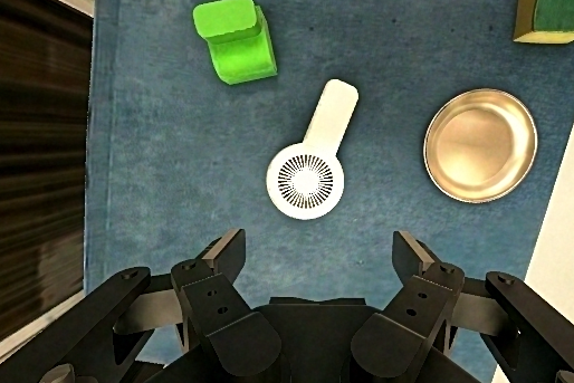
Q: How much up or down, in tool terms, separates the jaws' aim from the bright green block at <242, 47>?
A: up: 6.2 in
Q: In this wrist-cam shot, should you move up or down to point straight at the sponge at <544, 0>?
A: up
Q: What move in the plane perpendicular to the gripper's axis makes the tool tip face the metal plate at <477, 155> head-on?
A: right: 7.9 in; up: 1.5 in
Q: How far would my fingertips travel in a straight line to get to the surface at <250, 216>?
A: 7.9 in
Q: How far forward is the sponge at <544, 0>, measured from the fingertips along where the gripper points?
A: 5.6 in
Q: how far forward along the gripper's axis is the bright green block at <242, 47> relative to the finger tips
A: 5.3 in
